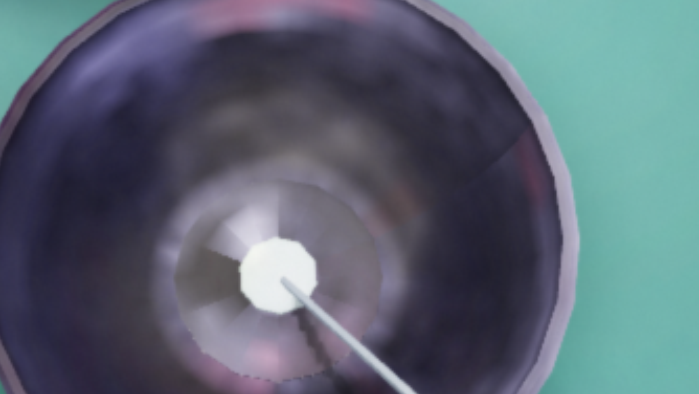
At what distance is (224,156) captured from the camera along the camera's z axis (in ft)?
0.504

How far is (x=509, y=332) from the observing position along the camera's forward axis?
0.433ft

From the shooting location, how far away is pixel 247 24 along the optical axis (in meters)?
0.144

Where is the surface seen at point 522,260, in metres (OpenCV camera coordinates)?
(0.024, 0.009, 0.135)

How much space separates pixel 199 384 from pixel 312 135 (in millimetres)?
43

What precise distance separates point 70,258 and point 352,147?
47mm

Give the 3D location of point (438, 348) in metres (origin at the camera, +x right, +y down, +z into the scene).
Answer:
(0.013, 0.022, 0.141)

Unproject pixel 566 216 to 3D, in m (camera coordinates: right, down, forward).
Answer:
(0.028, 0.003, 0.125)

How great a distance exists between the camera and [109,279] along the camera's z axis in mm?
143

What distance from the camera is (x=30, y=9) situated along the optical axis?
0.549 ft

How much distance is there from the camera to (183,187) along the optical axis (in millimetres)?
152

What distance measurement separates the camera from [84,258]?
0.141m

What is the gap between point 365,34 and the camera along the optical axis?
144 mm

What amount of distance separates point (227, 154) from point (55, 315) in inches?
1.50

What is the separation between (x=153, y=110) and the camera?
147mm
